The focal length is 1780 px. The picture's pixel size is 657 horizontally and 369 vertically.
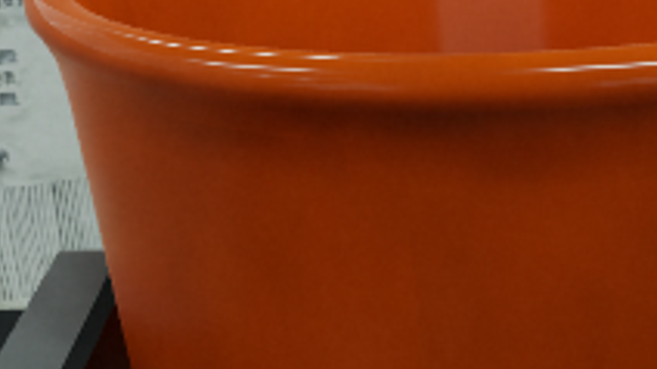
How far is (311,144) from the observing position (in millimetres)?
101

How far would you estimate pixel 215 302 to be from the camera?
0.112 m

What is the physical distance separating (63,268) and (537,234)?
0.179 feet

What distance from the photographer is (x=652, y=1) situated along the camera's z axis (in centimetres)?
16.3

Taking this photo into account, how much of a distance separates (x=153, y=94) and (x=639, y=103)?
3.0cm

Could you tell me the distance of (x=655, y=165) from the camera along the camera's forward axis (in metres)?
0.097

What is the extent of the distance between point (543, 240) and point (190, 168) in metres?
0.023

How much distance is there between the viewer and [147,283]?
11.8 cm

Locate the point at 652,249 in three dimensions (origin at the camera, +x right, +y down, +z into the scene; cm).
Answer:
(1.8, 0.4, 9.9)

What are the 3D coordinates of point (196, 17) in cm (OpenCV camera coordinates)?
(-1.1, -1.4, 15.0)

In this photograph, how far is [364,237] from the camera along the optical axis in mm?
102

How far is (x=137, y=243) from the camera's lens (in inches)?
4.62

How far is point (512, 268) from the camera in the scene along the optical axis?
0.328 ft

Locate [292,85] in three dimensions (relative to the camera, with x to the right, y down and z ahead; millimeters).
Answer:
(-2, -5, 98)

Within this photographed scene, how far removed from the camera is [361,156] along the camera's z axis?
10.0 cm
